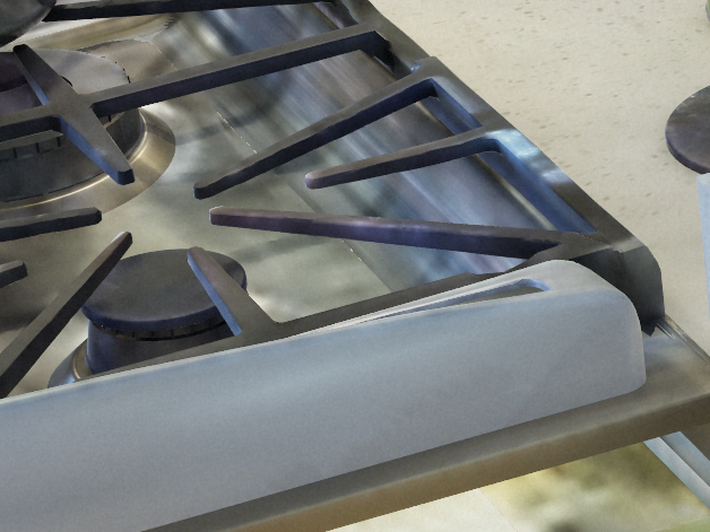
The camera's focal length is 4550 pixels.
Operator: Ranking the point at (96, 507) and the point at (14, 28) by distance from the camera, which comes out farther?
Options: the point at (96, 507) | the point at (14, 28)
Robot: the point at (14, 28)
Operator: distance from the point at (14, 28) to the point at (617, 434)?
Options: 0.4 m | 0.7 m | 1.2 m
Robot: 0.4 m
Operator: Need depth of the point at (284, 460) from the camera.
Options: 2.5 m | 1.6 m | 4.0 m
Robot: 1.6 m
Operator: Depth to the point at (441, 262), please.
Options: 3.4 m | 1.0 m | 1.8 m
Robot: 1.8 m
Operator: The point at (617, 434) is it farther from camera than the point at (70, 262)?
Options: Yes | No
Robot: No
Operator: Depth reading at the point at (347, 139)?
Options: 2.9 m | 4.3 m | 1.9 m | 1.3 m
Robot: 1.9 m
